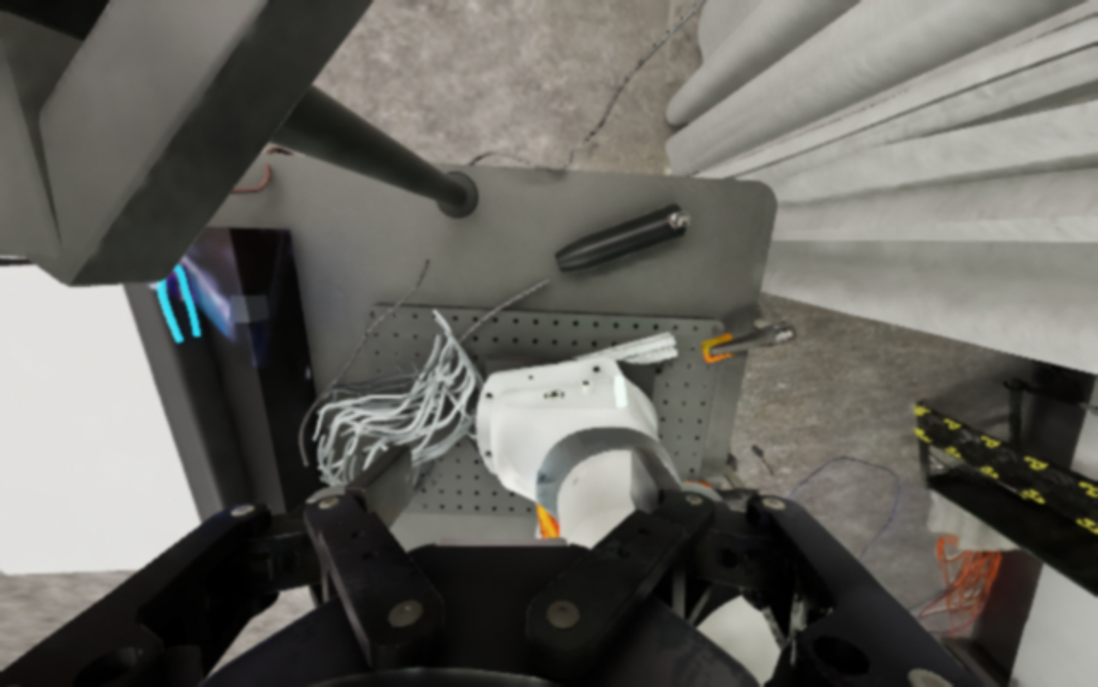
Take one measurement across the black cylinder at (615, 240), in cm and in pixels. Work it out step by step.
Actual size: about 15.0 cm
Endpoints: (557, 261), (689, 215)
Size in the image = sqrt((689 - 557)^2 + (261 - 215)^2) = 140 px
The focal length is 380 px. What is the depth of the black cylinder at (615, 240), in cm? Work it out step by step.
Depth = focal length * actual size / size in the image = 380 * 15.0 / 140 = 40.7 cm
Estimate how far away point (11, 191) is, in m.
0.069
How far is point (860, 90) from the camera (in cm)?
51.3
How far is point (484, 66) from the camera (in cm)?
115.7
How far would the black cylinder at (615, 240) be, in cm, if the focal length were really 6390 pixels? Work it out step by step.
Depth = focal length * actual size / size in the image = 6390 * 15.0 / 140 = 684.6 cm
